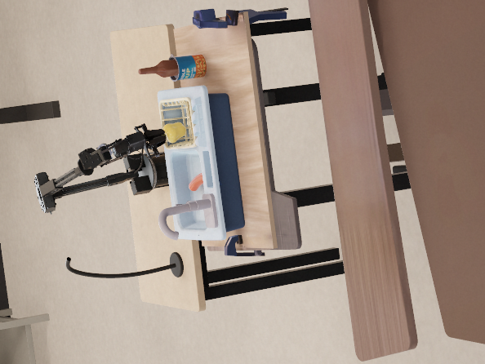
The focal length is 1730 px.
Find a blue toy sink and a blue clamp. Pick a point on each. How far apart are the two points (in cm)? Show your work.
Blue toy sink: at (212, 125), depth ≈ 436.5 cm
Blue clamp: at (199, 16), depth ≈ 432.8 cm
Gap across the image ≈ 27.2 cm
Depth gap = 436.5 - 432.8 = 3.7 cm
Straight-line distance = √(gap across the image² + depth gap²) = √(27.2² + 3.7²) = 27.5 cm
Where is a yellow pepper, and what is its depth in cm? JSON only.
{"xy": [172, 134], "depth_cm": 449.9}
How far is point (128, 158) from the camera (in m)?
4.725
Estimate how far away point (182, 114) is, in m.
4.559
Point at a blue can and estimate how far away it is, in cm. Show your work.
Location: (186, 68)
Edges: (189, 54), (192, 78)
Apparent size = √((192 - 189)² + (78 - 54)²) = 24 px
True size ≈ 6.1 cm
Distance from the camera = focal length × true size / apparent size = 1730 × 6.1 / 24 = 439.7 cm
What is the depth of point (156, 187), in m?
4.762
